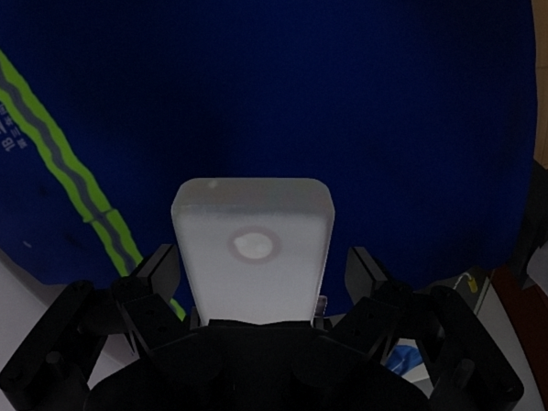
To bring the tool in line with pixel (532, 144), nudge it right.
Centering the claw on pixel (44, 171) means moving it 10.1 inches to the left and 1.4 inches up.
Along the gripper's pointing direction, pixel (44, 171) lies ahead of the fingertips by 5.5 inches.
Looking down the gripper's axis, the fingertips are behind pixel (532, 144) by 5.0 inches.
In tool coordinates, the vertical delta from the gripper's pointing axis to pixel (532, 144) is 3.0 inches up.
